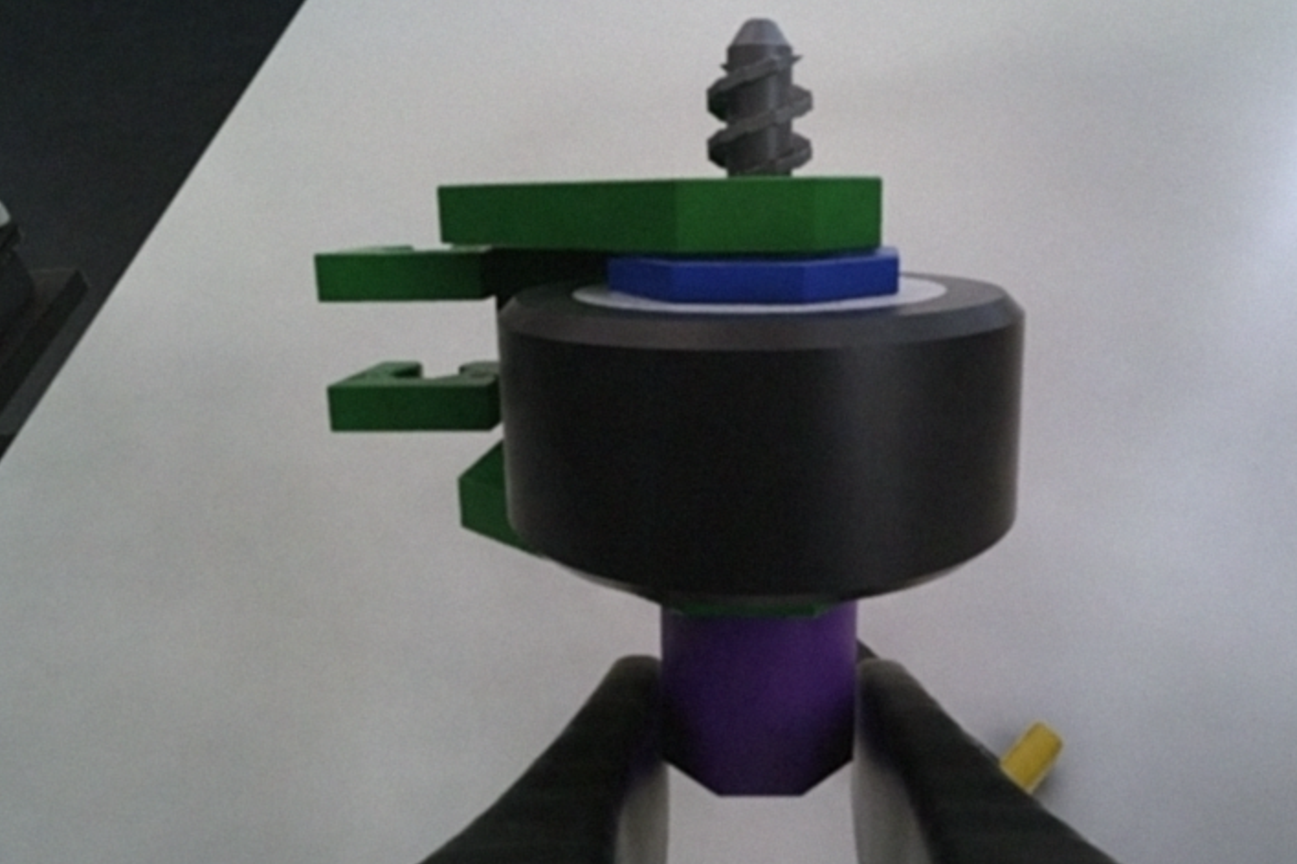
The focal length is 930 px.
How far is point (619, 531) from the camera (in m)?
0.080
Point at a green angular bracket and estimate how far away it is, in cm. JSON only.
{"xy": [483, 259], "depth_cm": 13.1}
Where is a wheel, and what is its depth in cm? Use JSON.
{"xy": [626, 408], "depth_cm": 7.8}
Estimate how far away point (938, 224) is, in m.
0.330
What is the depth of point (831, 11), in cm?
50.6
